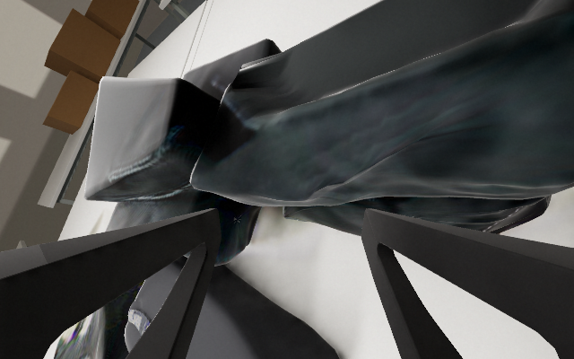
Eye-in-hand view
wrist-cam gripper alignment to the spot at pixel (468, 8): 0.096m to the right / 0.093m up.
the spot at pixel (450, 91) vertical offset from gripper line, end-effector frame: 0.050m up.
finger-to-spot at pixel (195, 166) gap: 0.128m.
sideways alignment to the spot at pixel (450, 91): 0.060m to the right.
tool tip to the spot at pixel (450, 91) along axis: 0.012m.
